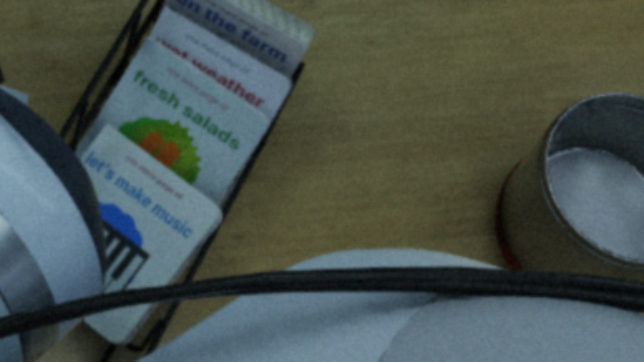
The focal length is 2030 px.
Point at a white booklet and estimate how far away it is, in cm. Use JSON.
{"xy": [180, 34], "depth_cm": 119.8}
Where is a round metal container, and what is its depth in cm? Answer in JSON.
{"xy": [603, 213], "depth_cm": 126.5}
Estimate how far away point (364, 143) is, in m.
1.279
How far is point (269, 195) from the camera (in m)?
1.249
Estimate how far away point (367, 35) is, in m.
1.314
